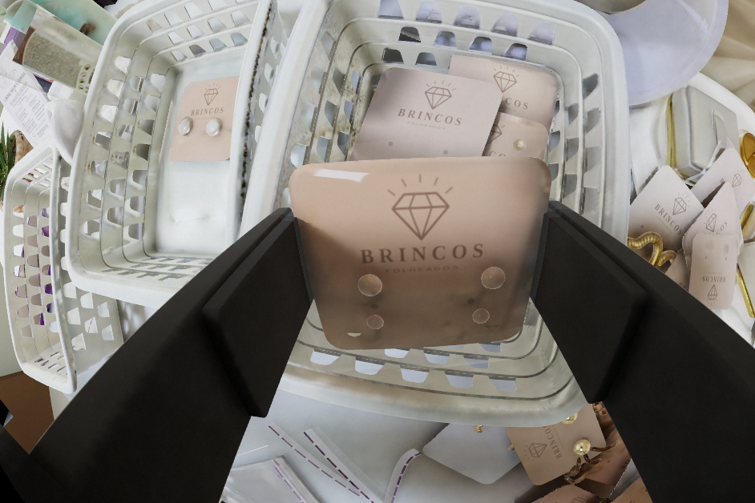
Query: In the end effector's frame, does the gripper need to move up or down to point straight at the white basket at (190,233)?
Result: down
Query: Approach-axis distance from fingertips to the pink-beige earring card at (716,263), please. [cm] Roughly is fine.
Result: 3 centimeters
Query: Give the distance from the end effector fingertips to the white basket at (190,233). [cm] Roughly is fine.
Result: 15 centimeters
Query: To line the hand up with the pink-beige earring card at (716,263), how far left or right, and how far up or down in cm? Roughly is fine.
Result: 17 centimeters right; 3 centimeters down
